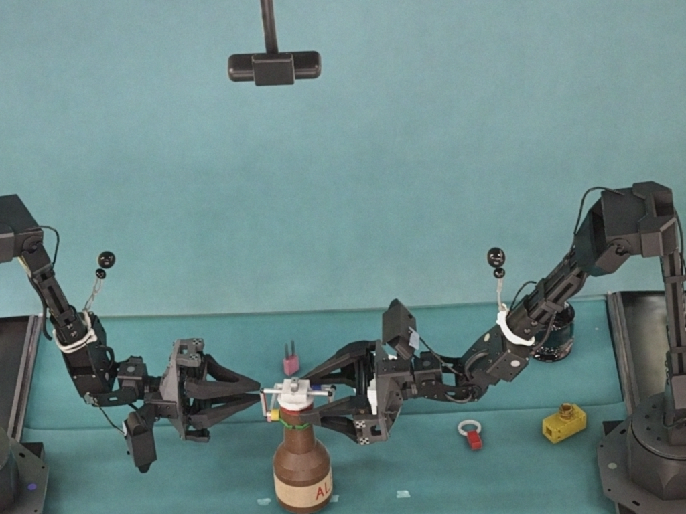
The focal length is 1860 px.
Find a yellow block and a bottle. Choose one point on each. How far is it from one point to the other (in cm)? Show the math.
Yellow block: at (573, 416), depth: about 254.7 cm
Bottle: at (299, 479), depth: about 242.6 cm
Difference across the image: about 37.8 cm
Depth difference = 254.7 - 242.6 = 12.1 cm
Straight-line distance = sqrt(difference across the image^2 + depth difference^2) = sqrt(37.8^2 + 12.1^2) = 39.7 cm
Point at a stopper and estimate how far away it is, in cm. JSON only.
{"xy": [301, 397], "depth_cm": 236.5}
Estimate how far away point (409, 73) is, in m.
2.549
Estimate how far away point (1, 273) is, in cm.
276.9
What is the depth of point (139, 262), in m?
2.756
